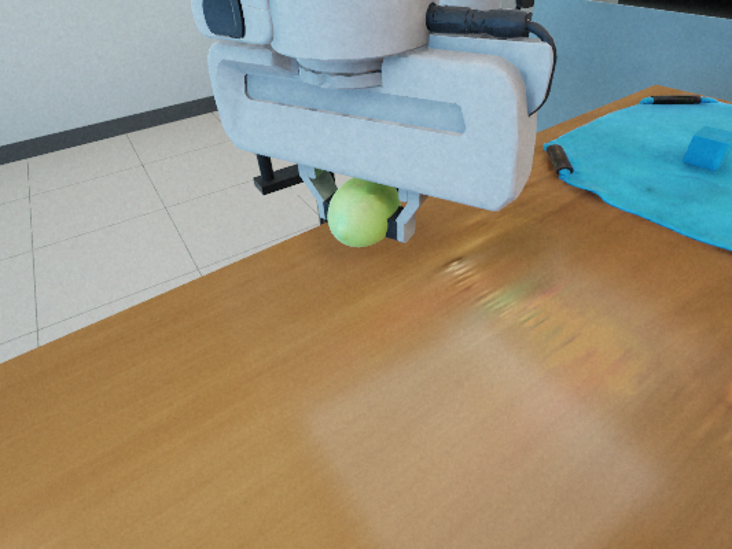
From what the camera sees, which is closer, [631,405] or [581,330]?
[631,405]

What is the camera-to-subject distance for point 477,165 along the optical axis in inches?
8.86

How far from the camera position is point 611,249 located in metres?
0.34

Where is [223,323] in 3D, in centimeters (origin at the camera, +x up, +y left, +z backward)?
(-3.3, 9.7, -30.2)

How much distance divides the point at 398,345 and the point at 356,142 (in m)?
0.12

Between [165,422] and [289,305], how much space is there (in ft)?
0.35

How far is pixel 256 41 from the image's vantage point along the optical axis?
0.23 metres

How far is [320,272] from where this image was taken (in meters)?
0.34

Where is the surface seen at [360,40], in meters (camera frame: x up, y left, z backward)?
(0.104, 0.003, -0.199)

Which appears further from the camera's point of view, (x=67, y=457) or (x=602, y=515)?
(x=67, y=457)

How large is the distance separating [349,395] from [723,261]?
0.934ft

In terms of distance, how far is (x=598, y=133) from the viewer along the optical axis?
19.26 inches

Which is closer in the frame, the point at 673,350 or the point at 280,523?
the point at 280,523

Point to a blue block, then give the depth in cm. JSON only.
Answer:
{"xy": [699, 150], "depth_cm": 41.3}

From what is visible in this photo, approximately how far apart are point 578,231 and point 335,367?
228mm

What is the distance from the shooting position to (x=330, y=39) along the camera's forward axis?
0.20 meters

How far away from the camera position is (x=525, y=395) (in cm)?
24.7

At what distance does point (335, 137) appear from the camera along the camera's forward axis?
261mm
